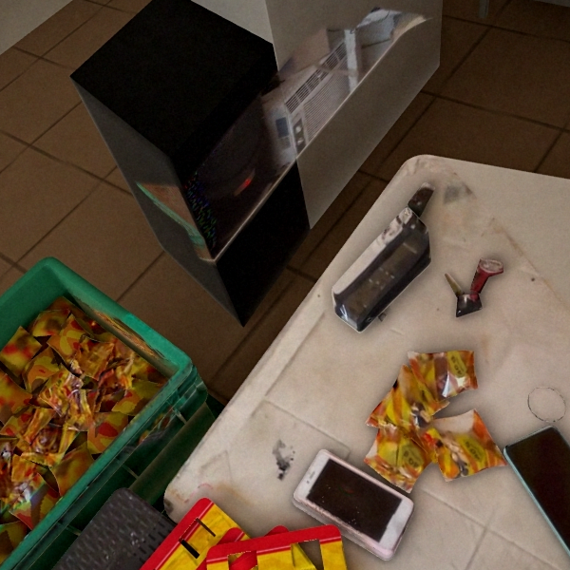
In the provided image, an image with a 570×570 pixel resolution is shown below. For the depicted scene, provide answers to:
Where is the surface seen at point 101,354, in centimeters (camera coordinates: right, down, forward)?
(-31.3, 11.9, 101.6)

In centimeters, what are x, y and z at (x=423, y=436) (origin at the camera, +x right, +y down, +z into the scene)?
(17.5, 19.3, 76.7)

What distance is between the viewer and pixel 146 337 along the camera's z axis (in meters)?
0.958

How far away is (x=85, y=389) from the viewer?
3.310 ft

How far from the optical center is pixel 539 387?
2.603 feet

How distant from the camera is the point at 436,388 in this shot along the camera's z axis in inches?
31.38

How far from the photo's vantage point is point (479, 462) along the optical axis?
73.8 centimetres

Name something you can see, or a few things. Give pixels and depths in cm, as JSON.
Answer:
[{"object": "white phone", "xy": [363, 521], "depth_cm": 72.6}, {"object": "black phone", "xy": [552, 490], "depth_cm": 71.2}, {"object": "snack bag", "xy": [457, 368], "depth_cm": 80.5}, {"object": "dark grey package", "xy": [362, 283], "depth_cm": 89.0}]

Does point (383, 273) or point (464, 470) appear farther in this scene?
point (383, 273)

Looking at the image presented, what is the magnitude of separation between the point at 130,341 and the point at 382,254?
48.5 centimetres

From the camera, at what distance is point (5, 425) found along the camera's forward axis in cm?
97.0

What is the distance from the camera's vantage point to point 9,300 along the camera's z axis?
105.8cm

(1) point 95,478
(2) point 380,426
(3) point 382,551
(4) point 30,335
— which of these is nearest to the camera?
(3) point 382,551

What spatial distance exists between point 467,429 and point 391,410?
0.096 meters

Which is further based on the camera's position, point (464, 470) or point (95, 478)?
point (95, 478)

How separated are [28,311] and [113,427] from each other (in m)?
0.317

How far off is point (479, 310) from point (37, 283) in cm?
76.7

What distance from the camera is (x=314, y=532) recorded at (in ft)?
2.344
